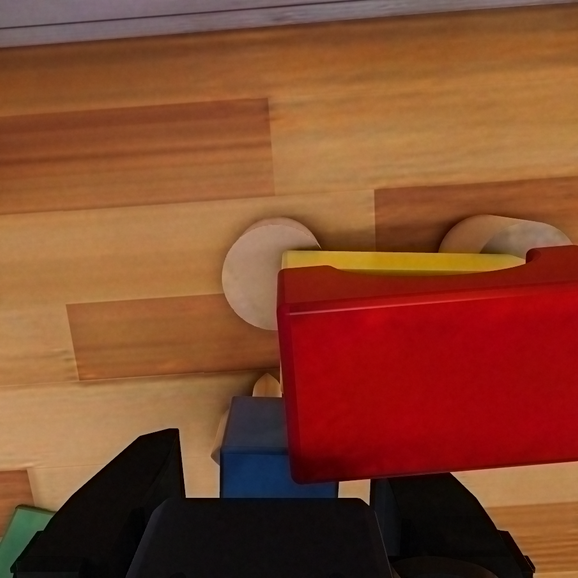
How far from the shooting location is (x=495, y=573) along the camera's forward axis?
0.254 feet

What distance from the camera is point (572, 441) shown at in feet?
0.23

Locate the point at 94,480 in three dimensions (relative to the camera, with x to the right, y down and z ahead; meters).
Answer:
(-0.042, 0.042, 0.101)

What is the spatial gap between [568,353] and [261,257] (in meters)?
0.07

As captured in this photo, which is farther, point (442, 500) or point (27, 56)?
point (27, 56)

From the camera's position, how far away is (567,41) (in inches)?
5.47

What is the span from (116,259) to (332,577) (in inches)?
5.03

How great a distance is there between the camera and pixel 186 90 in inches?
5.56

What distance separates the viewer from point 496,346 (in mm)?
66

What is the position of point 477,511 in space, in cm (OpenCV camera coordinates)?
(3.7, 4.4, 9.2)

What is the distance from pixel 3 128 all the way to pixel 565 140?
17.6cm

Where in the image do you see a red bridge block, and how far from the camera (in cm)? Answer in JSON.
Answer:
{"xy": [445, 386], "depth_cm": 6.8}

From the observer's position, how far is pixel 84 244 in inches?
5.96

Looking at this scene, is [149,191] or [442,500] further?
[149,191]

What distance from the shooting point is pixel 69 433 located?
0.17 metres

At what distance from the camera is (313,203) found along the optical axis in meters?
0.15

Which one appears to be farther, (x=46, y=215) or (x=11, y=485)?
(x=11, y=485)

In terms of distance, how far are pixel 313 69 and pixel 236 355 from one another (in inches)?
3.76
